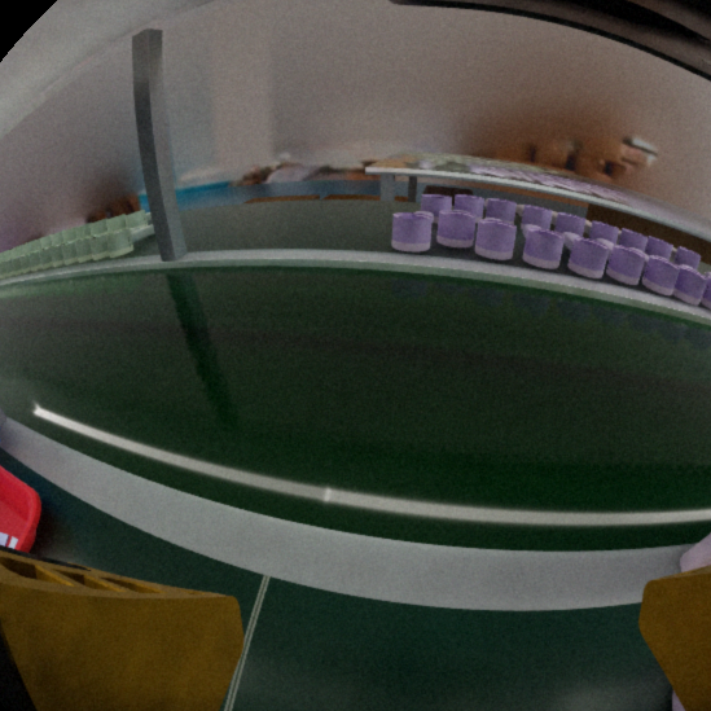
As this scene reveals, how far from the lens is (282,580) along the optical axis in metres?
0.176

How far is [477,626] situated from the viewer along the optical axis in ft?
0.473

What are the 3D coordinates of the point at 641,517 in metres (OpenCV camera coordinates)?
(0.211, 0.120, 0.186)

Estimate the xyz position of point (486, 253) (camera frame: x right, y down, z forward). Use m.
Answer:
(0.203, -0.166, 0.526)

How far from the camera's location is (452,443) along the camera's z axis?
266 millimetres

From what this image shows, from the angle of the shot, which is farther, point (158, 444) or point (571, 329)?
point (571, 329)

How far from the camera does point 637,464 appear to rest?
0.224m

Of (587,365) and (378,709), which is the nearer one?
(378,709)

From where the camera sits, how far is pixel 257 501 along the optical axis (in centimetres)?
23.5

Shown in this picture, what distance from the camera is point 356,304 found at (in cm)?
44.9

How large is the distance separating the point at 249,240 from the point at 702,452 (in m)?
0.770

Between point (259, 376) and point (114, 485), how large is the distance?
0.568ft

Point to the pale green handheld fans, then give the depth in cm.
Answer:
[47, 250], 75.7 cm

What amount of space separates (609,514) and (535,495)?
62mm

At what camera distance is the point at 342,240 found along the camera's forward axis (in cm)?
61.9

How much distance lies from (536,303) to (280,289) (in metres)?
0.359

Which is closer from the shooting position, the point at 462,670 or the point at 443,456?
the point at 462,670

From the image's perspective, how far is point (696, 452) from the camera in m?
0.219
